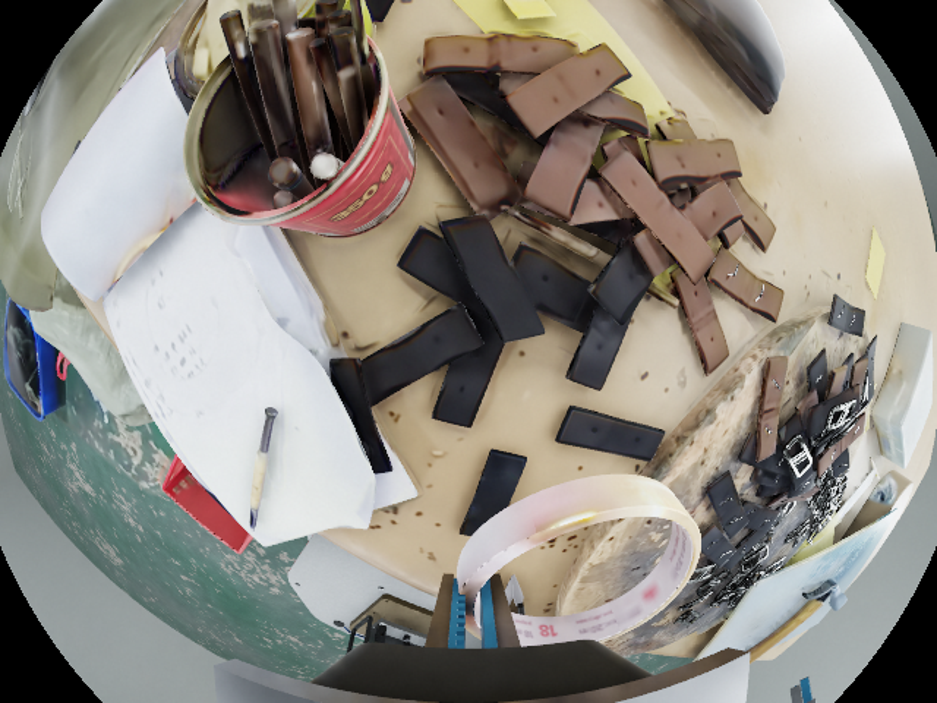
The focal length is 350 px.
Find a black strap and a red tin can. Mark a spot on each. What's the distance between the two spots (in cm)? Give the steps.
Black strap: at (460, 340), depth ≈ 14.6 cm
Red tin can: at (210, 150), depth ≈ 7.8 cm
Difference across the image ≈ 10.0 cm
Depth difference = 14.6 - 7.8 = 6.8 cm
Distance = sqrt(difference across the image^2 + depth difference^2) = sqrt(10.0^2 + 6.8^2) = 12.1 cm
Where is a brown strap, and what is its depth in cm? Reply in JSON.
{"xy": [767, 416], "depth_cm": 15.1}
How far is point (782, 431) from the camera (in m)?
0.150
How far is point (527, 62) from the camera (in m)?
0.108
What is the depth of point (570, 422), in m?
0.163
